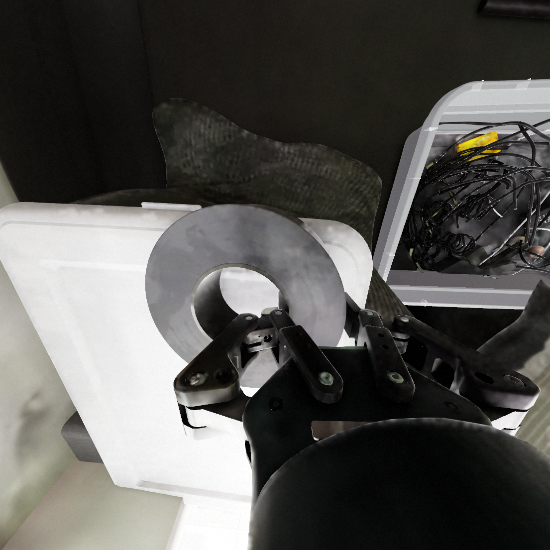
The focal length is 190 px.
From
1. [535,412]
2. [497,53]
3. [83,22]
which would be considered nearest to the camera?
[535,412]

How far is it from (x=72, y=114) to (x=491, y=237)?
929 millimetres

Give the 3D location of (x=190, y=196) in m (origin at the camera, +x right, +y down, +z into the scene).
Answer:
(-0.134, -0.123, 0.318)

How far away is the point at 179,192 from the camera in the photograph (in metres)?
0.32

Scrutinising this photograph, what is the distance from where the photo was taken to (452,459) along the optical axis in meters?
0.03

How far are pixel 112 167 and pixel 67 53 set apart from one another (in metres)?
0.14

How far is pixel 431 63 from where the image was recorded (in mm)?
403

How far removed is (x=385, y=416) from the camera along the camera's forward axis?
61mm

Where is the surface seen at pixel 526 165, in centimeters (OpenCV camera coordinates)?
(58.2, -25.0, 45.1)

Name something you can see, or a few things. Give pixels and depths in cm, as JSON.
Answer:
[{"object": "black cables", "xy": [543, 214], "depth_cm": 46.2}]

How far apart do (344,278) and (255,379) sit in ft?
0.41

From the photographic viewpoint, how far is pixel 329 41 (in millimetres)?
401

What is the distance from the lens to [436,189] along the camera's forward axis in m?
0.48

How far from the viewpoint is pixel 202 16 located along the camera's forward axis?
1.309 feet

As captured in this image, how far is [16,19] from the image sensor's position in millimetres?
267

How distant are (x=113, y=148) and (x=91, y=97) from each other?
6.9 cm

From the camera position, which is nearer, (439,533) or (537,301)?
(439,533)

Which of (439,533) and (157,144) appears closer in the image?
(439,533)
